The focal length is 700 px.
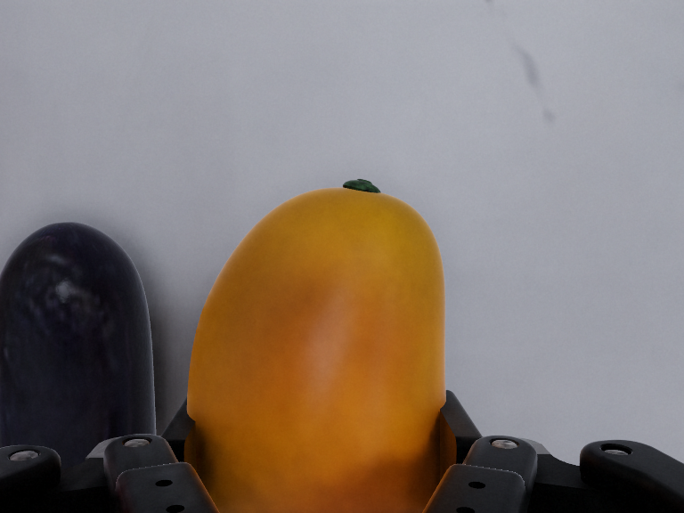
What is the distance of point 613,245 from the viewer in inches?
9.00

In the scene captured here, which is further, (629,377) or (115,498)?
(629,377)

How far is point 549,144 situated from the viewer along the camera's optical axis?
225 mm

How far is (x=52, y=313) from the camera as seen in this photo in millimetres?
186

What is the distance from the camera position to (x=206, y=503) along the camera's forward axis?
0.310ft

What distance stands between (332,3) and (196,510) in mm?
171

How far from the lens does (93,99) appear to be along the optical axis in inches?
8.63

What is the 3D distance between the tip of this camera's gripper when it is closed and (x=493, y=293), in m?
0.081

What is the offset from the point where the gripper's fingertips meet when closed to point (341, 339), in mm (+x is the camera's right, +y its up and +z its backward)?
(5, 27, 37)

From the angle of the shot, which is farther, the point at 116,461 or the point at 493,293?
the point at 493,293

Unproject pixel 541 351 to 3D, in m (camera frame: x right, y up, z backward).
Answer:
(0.065, -0.031, -0.231)

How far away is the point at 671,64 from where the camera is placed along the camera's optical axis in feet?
0.735

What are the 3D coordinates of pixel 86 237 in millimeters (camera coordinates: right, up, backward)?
(-73, 5, -197)

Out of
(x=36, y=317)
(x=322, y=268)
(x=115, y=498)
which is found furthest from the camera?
(x=36, y=317)

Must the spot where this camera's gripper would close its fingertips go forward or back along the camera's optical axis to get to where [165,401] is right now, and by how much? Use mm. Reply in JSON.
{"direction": "forward", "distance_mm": 50}

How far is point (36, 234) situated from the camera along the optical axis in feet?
0.639

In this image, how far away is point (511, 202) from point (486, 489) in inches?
5.49

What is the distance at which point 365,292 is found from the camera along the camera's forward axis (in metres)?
0.145

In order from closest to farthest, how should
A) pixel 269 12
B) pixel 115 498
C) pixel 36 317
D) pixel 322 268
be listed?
pixel 115 498 < pixel 322 268 < pixel 36 317 < pixel 269 12

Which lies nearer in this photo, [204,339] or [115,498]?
[115,498]

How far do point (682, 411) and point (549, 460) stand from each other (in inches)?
4.88

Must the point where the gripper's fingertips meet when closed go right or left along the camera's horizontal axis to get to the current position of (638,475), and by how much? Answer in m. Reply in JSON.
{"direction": "right", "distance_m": 0.053}

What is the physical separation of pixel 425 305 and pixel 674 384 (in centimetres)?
12.6

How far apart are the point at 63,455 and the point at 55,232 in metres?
0.062

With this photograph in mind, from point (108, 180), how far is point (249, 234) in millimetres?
87

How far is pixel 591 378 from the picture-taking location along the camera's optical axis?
0.232m

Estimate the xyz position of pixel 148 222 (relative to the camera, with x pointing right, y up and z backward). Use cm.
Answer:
(-6.2, 1.1, -22.3)
